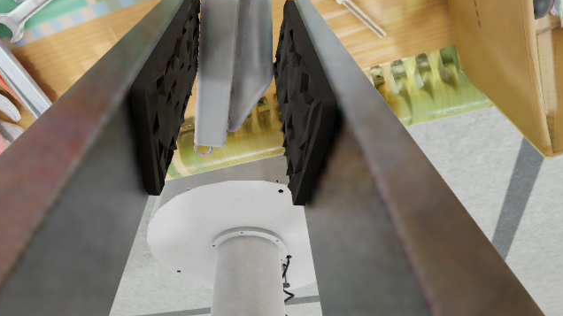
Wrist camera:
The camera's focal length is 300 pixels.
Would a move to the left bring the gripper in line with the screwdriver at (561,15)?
No
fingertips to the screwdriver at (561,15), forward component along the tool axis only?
118 millimeters
